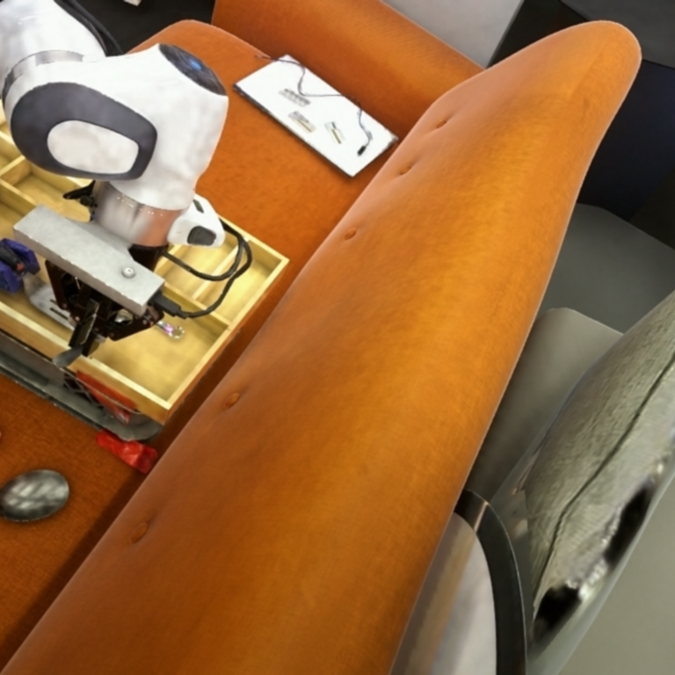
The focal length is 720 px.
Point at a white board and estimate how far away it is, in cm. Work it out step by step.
Position in the image: (322, 104)
Endpoints: (262, 68), (377, 158)
Apparent size = √((377 − 262)² + (158 − 68)²) = 146 px
Actual size ≈ 30.9 cm
Depth = focal length × actual size / apparent size = 720 × 30.9 / 146 = 152.4 cm
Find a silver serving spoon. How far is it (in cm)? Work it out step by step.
Position in the image: (40, 487)
Endpoints: (20, 474), (33, 520)
Apparent size = √((33 − 20)² + (520 − 474)²) = 48 px
Actual size ≈ 6.0 cm
Depth = focal length × actual size / apparent size = 720 × 6.0 / 48 = 90.0 cm
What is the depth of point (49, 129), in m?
0.585
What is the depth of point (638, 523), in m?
0.617
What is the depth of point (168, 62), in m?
0.625
